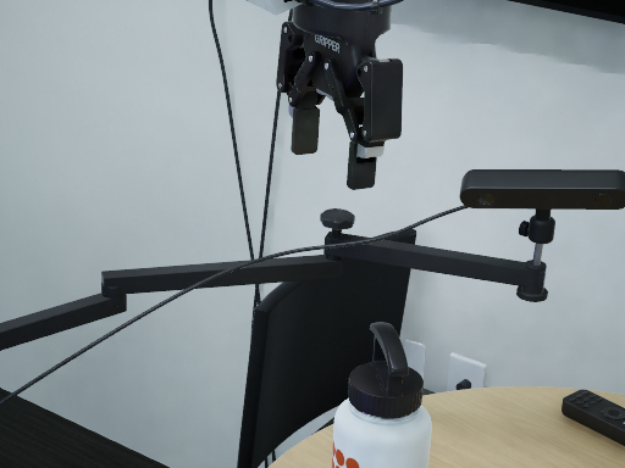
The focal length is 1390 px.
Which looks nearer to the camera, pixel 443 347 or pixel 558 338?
pixel 558 338

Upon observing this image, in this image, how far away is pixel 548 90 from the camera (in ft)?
6.74

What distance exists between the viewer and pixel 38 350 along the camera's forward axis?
297.0cm

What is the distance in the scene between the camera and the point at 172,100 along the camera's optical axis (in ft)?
8.27

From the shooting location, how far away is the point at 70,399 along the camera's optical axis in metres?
2.95

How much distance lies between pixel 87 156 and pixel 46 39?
237 mm

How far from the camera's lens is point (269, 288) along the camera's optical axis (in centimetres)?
251.1

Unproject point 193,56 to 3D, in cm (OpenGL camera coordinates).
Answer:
(-21.1, 31.4, -245.8)

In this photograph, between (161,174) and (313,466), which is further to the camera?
(161,174)

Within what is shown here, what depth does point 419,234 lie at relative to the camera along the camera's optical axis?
7.460 ft

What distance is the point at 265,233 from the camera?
247.8cm

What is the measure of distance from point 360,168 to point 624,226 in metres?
1.08

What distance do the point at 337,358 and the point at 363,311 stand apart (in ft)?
0.28

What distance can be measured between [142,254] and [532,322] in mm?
845

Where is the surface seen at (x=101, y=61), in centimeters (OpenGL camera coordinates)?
(-39.4, 32.3, -260.0)

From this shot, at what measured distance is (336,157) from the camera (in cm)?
233.1

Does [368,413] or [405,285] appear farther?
[405,285]
